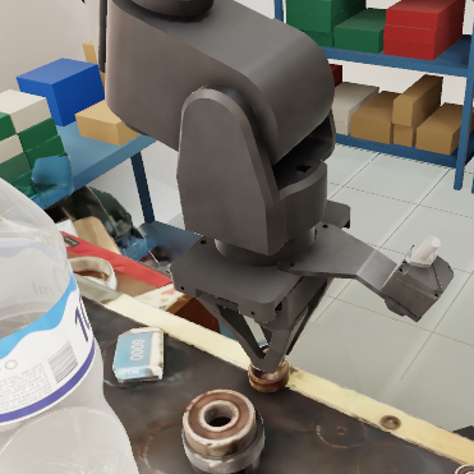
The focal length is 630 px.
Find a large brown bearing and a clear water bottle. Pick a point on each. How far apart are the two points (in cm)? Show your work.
Large brown bearing: at (225, 435), depth ≈ 39.2 cm
Clear water bottle: at (42, 367), depth ≈ 28.0 cm
Offset across the image ≈ 9.4 cm
Depth offset = 39.2 - 28.0 = 11.2 cm
Straight-line distance = sqrt(offset across the image^2 + depth offset^2) = sqrt(9.4^2 + 11.2^2) = 14.6 cm
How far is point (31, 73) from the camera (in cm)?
175.5
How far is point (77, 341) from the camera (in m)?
0.297
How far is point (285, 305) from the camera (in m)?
0.330
